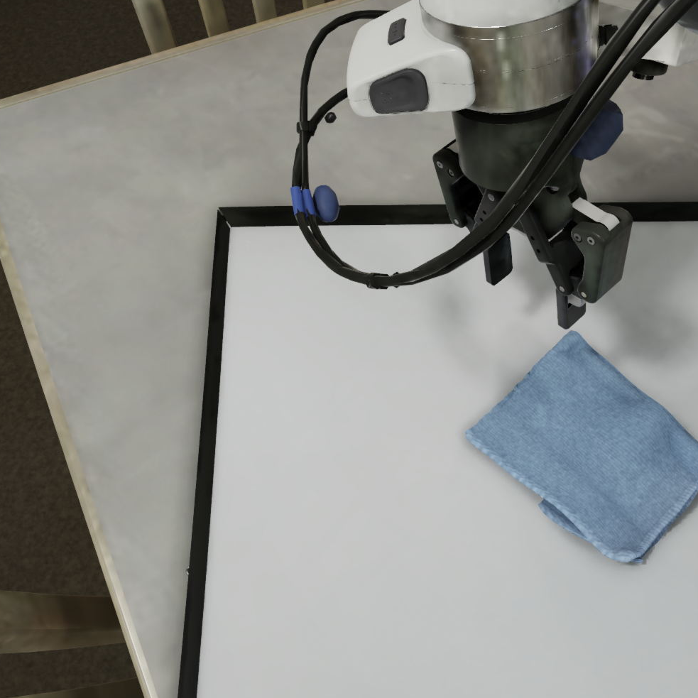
1. In this image, is the blue towel narrower than 90 millimetres?
no
2. What's the range from the camera to the blue towel? Tell me briefly.
The blue towel sits 535 millimetres from the camera.
